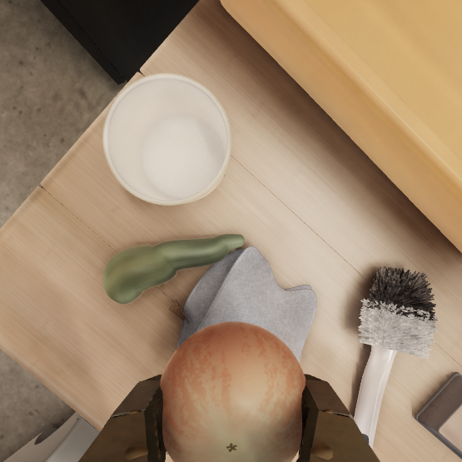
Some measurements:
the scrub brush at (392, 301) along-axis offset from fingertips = 12 centimeters.
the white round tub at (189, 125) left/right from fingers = Left by 5 centimeters.
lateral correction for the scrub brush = Right.
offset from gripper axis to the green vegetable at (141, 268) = Left by 8 centimeters; up by 3 centimeters.
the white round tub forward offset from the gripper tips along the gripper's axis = 17 centimeters.
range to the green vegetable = 29 centimeters.
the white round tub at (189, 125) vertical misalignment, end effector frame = Up by 16 centimeters.
